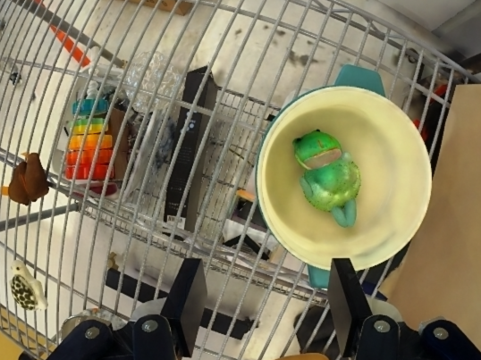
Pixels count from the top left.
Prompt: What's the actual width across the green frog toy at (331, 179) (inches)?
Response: About 1.8 in

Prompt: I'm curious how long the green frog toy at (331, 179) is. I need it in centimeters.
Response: About 7.8 cm

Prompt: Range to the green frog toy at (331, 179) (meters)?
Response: About 0.205 m

